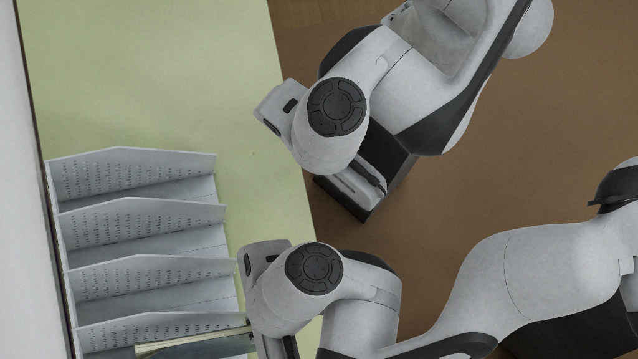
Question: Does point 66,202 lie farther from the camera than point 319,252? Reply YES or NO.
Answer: YES

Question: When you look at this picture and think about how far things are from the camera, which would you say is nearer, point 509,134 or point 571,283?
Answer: point 571,283

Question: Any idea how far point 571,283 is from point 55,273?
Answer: 0.83 metres

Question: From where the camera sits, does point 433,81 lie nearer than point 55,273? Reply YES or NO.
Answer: YES

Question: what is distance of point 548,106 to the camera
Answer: 3.22 metres

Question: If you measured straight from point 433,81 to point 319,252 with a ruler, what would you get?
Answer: 0.26 metres

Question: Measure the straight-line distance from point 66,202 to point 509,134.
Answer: 1.18 metres

